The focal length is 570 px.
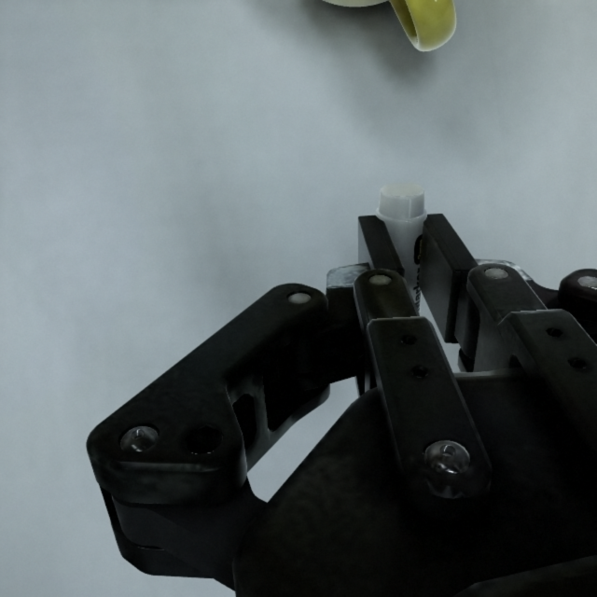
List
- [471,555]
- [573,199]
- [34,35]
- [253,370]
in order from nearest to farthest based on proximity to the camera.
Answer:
[471,555] < [253,370] < [573,199] < [34,35]

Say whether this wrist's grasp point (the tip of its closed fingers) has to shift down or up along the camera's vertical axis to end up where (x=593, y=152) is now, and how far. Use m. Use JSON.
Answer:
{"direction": "up", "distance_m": 0.054}

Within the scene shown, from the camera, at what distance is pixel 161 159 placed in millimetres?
307

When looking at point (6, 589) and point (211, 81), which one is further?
point (6, 589)

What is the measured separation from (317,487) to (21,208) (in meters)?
0.306

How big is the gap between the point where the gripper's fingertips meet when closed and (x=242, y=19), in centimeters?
17.8

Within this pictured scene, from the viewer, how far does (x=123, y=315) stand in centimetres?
33.2

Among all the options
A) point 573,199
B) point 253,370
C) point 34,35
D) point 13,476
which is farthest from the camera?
point 13,476

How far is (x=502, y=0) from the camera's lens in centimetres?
26.4

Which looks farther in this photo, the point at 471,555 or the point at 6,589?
the point at 6,589

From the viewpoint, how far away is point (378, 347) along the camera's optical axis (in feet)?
0.320

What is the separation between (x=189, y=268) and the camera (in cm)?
31.8

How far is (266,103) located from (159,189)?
7.5 cm

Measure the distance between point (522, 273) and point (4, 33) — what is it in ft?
0.997

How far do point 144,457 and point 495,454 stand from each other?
0.051 metres

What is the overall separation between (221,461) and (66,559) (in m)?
0.362

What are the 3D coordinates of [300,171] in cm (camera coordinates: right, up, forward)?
(0.1, 6.6, 29.6)

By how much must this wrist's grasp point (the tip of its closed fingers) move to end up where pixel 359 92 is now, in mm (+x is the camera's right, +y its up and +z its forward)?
(0, 87, 112)

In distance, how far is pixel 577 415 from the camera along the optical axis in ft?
0.267

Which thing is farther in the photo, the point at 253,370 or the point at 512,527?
the point at 253,370

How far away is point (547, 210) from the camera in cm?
28.1

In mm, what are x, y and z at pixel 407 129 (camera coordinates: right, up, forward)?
(54, 84, 283)

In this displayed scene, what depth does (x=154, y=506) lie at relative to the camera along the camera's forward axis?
8.6cm

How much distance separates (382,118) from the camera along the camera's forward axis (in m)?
0.284

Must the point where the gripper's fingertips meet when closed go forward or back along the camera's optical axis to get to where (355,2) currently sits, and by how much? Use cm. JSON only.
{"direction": "forward", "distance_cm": 8.9}

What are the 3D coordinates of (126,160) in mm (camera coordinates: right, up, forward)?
(-94, 75, 311)

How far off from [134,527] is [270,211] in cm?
23.0
